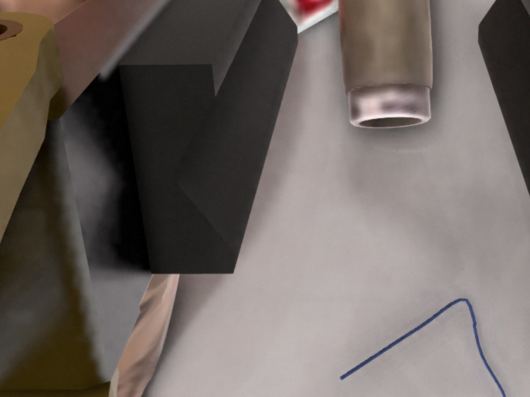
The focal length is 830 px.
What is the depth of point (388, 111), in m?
0.152
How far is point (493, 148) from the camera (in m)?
0.163
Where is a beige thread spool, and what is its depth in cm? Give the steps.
Pixel: (392, 77)
Edges: (340, 41), (431, 36)
Span in the image = sqrt((431 - 340)**2 + (41 - 36)**2) = 91 px
True span ~ 1.7 cm
Distance from the camera = focal length * true span / span in the image = 830 * 1.7 / 91 = 15.5 cm
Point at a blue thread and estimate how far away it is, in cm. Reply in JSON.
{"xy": [427, 322], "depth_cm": 14.9}
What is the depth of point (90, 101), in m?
0.060
